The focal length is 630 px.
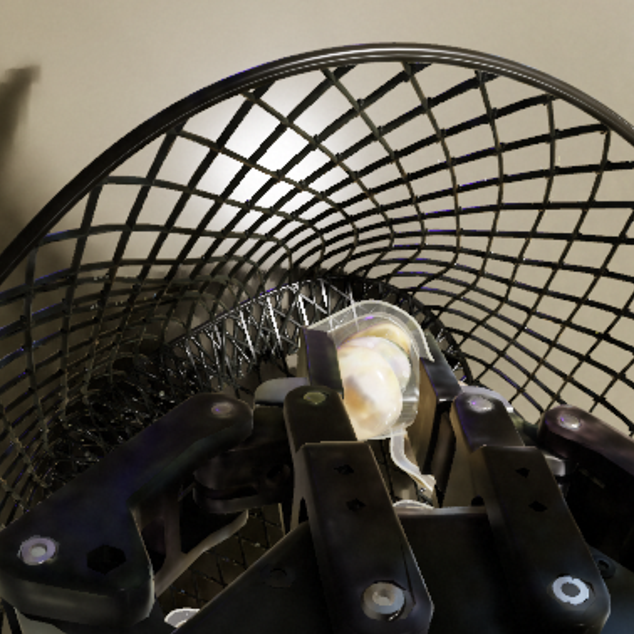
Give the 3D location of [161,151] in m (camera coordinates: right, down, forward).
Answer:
(-0.023, -0.024, 0.089)

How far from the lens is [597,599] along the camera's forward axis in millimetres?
72

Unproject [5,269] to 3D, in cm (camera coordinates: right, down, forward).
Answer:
(-4.3, -0.7, 8.0)

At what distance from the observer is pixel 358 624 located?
68 millimetres

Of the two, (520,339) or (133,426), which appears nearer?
(133,426)

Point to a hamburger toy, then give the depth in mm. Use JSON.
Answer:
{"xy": [389, 406], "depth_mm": 146}

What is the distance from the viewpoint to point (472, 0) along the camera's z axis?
0.213 meters

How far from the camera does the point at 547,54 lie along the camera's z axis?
0.727ft

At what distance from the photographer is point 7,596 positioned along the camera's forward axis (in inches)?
2.94

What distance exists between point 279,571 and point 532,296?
0.165 metres

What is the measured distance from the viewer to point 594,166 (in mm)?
111

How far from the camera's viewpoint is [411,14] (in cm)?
20.7

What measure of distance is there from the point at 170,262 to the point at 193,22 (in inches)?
4.14

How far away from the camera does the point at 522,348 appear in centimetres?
17.9

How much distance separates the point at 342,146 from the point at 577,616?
0.162 m

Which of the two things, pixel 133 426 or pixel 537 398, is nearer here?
pixel 133 426

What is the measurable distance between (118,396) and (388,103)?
12.9cm

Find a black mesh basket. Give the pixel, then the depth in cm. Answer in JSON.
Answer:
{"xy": [359, 52], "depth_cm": 8.6}
